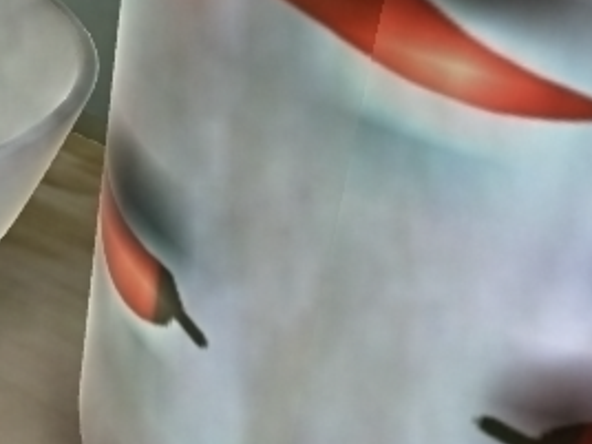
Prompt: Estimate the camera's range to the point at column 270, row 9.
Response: 15.6 centimetres.

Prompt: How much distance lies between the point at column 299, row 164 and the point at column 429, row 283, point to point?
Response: 2.0 centimetres.

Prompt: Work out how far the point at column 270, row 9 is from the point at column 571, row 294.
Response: 4.5 centimetres.

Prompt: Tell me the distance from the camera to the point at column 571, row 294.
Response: 15.0 centimetres.

